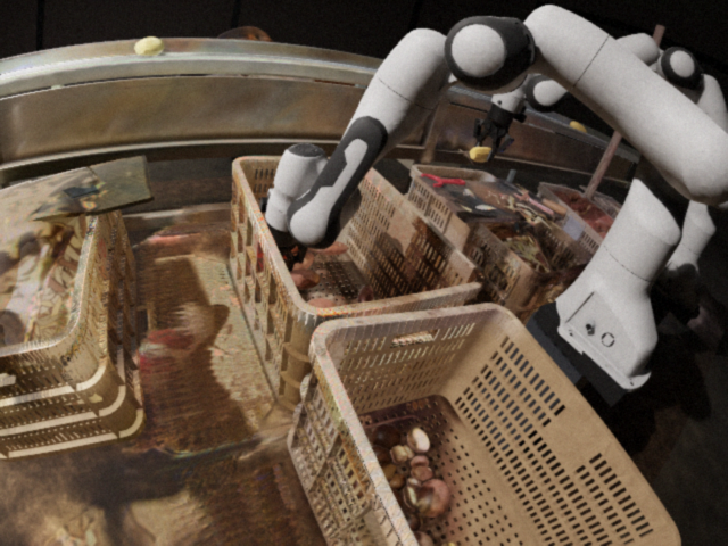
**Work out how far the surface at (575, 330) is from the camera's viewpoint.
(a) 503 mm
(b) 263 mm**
a

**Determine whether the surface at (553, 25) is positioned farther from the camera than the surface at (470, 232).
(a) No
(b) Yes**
a

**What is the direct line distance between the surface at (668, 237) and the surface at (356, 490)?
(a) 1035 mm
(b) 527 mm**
b

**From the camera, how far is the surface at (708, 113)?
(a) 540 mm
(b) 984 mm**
a

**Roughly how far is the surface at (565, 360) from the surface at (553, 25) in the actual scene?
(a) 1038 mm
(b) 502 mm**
b

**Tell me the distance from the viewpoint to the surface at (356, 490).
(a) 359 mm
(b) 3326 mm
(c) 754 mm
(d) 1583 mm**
a

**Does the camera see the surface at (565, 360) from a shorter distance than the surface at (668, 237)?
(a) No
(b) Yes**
a

